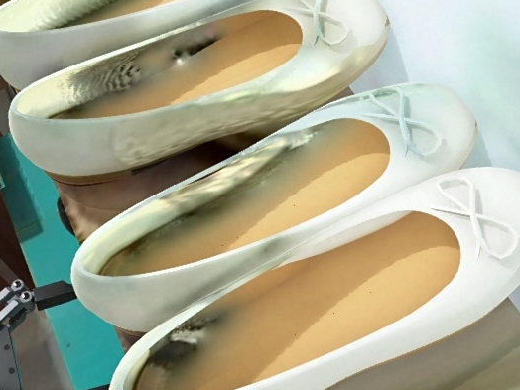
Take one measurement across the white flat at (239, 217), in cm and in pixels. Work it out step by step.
True size ≈ 24.3 cm
Endpoints: (81, 302), (462, 100)
Size in the image = √((462 - 81)² + (302 - 100)²) = 431 px
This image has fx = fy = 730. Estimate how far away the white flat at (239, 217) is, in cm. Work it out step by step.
Depth = focal length × true size / size in the image = 730 × 24.3 / 431 = 41.2 cm
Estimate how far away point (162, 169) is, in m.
0.467
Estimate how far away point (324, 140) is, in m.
0.450
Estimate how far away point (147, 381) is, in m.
0.383
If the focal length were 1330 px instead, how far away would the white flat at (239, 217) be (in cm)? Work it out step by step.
Depth = focal length × true size / size in the image = 1330 × 24.3 / 431 = 75.0 cm
